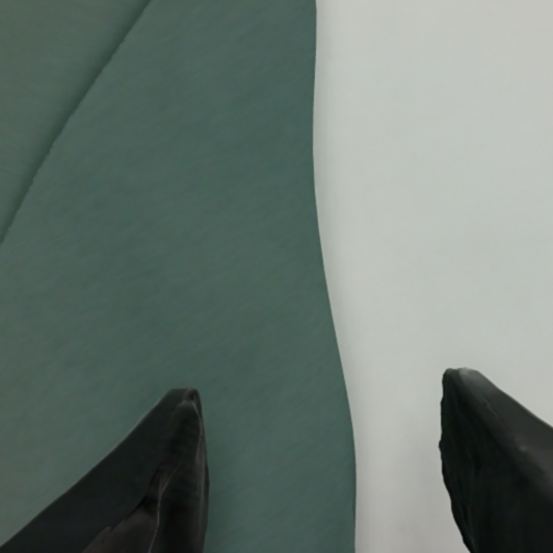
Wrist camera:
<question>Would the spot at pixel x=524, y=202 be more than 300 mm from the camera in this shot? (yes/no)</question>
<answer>No.</answer>
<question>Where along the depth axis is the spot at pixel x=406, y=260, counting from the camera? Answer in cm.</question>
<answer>16.1 cm.</answer>
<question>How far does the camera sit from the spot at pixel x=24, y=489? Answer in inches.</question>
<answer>6.5 in.</answer>
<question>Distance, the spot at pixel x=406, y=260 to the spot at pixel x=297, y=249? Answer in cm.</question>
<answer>2.8 cm.</answer>
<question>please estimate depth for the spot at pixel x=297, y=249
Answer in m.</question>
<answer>0.156 m.</answer>
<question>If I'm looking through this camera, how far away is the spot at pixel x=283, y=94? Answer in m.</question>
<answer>0.149 m.</answer>
